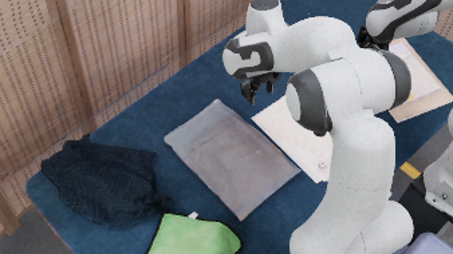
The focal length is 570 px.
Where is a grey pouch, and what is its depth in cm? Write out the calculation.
Pixel: (212, 147)
Endpoints: (203, 181), (257, 130)
Size in the image = √((257 - 203)² + (181 - 130)²) = 74 px
Real size ≈ 22.9 cm
Depth = focal length × real size / size in the image = 570 × 22.9 / 74 = 176.4 cm
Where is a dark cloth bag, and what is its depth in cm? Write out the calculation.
Pixel: (103, 195)
Endpoints: (59, 195), (152, 165)
Size in the image = √((152 - 59)² + (195 - 165)²) = 98 px
Real size ≈ 27.8 cm
Depth = focal length × real size / size in the image = 570 × 27.8 / 98 = 161.7 cm
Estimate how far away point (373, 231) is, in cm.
111.1
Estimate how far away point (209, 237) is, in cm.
151.6
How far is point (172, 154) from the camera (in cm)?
168.3
